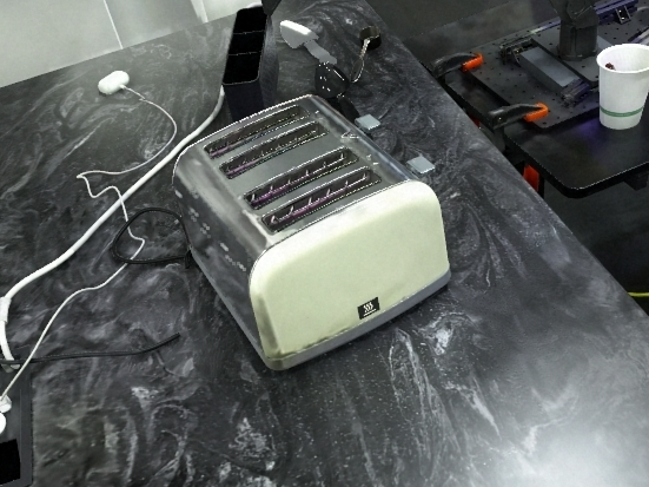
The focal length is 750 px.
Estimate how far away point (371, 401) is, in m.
0.83
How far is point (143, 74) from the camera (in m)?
1.47
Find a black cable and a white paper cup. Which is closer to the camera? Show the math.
Black cable: pixel (187, 262), depth ~ 102.5 cm
White paper cup: pixel (636, 61), depth ~ 119.4 cm
Compare the depths: 102.5 < 119.4
Closer: black cable
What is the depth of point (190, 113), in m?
1.33
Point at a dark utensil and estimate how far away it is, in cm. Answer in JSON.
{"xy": [366, 38], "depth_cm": 138.3}
